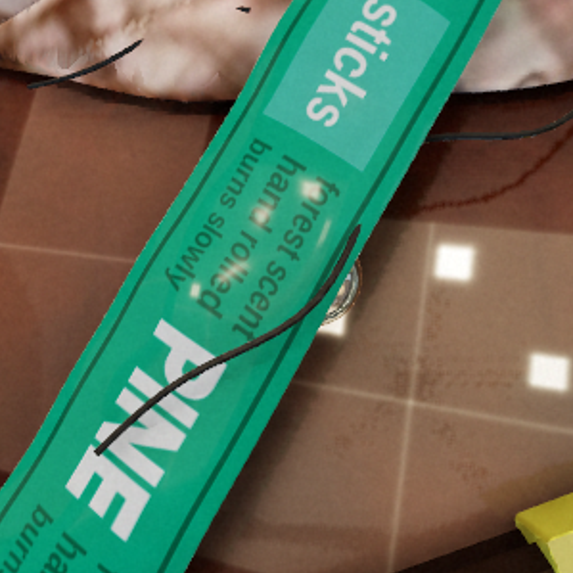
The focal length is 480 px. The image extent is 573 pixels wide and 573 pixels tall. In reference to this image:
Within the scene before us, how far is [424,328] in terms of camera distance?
93mm

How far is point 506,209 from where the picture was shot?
96mm

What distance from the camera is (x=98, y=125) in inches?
4.63

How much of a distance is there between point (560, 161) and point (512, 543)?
0.07 meters

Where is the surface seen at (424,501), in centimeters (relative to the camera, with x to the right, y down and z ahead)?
(2.4, 3.8, 8.5)

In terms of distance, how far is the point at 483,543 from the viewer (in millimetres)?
78

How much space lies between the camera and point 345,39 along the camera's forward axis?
0.264 ft

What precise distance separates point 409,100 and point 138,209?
0.06 metres

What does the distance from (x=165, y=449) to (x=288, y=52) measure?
0.07 m

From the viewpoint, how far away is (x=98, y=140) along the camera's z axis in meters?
0.12

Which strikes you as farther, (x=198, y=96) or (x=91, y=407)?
(x=198, y=96)

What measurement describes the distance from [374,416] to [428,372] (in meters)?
0.01

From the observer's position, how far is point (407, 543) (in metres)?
0.08

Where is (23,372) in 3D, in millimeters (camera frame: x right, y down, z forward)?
(-59, 19, 104)

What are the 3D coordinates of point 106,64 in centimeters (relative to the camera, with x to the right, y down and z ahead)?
(-4.2, -5.1, 10.9)

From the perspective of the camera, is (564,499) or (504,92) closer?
(564,499)

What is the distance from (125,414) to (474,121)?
0.09m

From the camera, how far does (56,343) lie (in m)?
0.10

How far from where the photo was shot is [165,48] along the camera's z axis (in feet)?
0.35

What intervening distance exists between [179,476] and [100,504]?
0.48 inches

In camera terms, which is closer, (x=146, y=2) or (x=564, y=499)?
(x=564, y=499)
